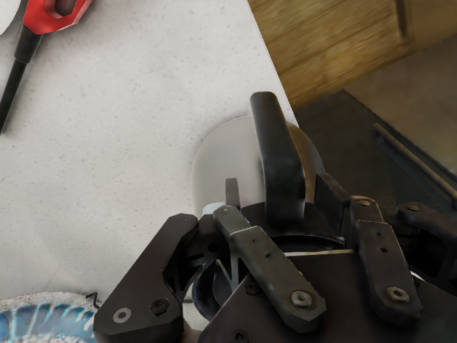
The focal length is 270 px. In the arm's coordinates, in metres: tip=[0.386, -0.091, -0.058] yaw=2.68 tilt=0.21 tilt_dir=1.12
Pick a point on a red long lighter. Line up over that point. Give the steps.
Red long lighter: pixel (42, 18)
Going straight down, the gripper lands at: (273, 184)
Error right in the image: about -0.180 m
Error up in the image: about 0.090 m
Image right, in the arm's axes = (cos(yaw), sin(yaw)) = (cos(2.68), sin(2.68)) = (-0.895, 0.445)
Image up, in the arm's axes = (-sin(yaw), cos(yaw)) = (-0.445, -0.895)
Move = error right * image right + error up * image up = -0.180 * (-0.895, 0.445) + 0.090 * (-0.445, -0.895) = (0.121, -0.161) m
Target = tip + move = (0.386, -0.091) + (0.121, -0.161) = (0.507, -0.252) m
Distance to move = sqrt(0.121^2 + (-0.161)^2) = 0.201 m
Lined up already (within 0.02 m)? 0.201 >= 0.02, so no
